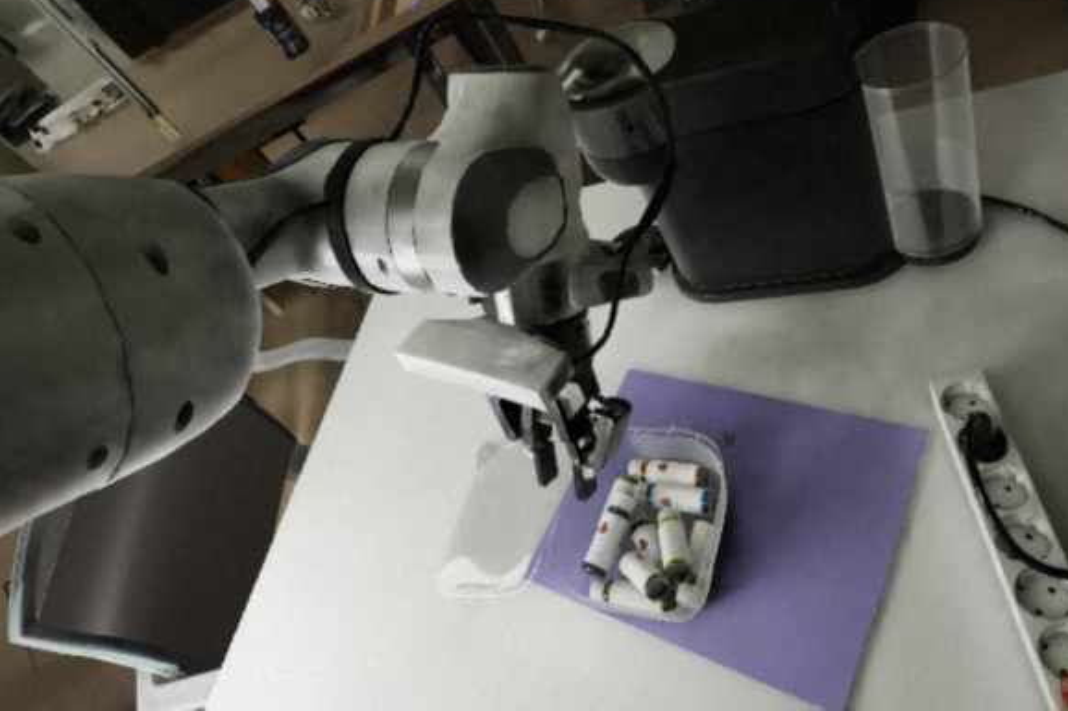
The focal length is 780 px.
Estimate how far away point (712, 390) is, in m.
0.82
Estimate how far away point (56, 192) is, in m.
0.24
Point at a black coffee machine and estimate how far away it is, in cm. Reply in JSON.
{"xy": [776, 174], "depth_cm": 74.6}
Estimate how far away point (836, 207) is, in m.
0.76
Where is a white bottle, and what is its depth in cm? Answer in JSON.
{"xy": [618, 525], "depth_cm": 72.1}
